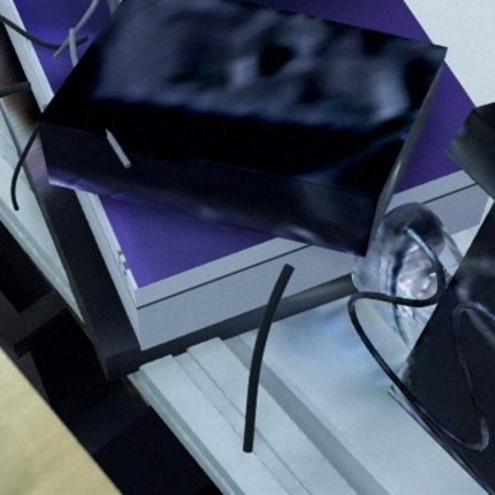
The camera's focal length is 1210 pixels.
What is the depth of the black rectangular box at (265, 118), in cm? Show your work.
Physical size ~ 14.0 cm
Edge pixels: (69, 73), (412, 153)
Size in the image = sqrt((412 - 69)**2 + (153 - 73)**2) = 352 px
Distance = focal length * physical size / size in the image = 1210 * 14.0 / 352 = 48.1 cm
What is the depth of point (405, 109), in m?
0.48
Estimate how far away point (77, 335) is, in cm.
91.3
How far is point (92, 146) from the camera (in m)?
0.48
